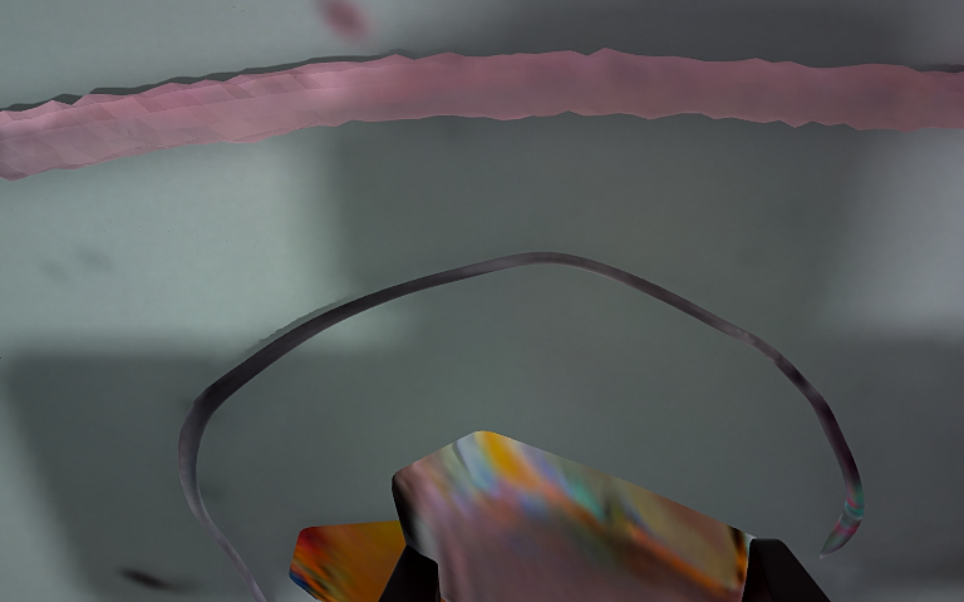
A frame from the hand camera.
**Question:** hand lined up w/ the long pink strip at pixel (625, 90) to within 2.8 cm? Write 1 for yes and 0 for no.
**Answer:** 0

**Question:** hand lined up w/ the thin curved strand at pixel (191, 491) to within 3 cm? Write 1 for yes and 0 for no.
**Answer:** 0

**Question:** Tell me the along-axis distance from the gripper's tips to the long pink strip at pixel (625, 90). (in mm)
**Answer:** 32 mm.

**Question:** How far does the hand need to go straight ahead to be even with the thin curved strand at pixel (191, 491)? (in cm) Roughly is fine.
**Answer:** Looks like 3 cm.

